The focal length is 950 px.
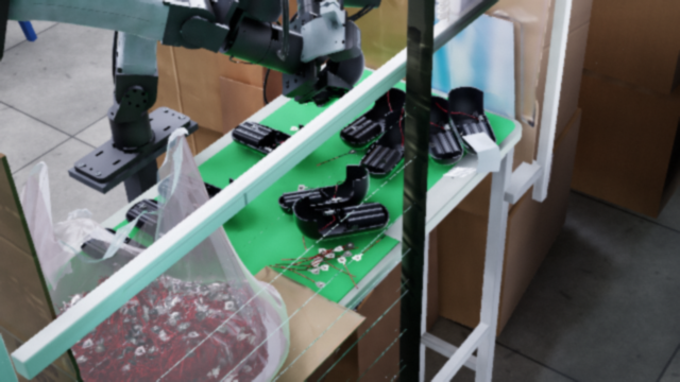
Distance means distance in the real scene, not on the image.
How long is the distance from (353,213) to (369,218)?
2.5 cm

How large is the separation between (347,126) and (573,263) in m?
1.05

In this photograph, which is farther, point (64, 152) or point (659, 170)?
point (64, 152)

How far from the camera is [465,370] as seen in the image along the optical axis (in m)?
2.12

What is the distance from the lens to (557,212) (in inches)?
93.02

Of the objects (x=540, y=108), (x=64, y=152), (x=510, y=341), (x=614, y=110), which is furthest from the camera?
(x=64, y=152)

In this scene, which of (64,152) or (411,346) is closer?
(411,346)

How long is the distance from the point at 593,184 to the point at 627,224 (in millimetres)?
146

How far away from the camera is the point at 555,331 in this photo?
219.7 centimetres

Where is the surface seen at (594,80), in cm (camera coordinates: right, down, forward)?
(63.6, -27.7, 237.7)

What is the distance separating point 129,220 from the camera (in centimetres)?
138.4

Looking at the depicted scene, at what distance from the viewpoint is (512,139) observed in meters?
1.54

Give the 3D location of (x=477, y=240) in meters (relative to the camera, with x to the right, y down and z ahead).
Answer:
(0.295, 0.106, 2.043)

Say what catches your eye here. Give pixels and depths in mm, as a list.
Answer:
- black battery holder [261, 139]: 1513 mm

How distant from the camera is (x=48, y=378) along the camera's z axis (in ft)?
2.87

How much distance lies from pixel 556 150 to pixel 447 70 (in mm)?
628

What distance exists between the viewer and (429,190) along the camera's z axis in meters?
1.44

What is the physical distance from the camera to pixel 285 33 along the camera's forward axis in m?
1.16
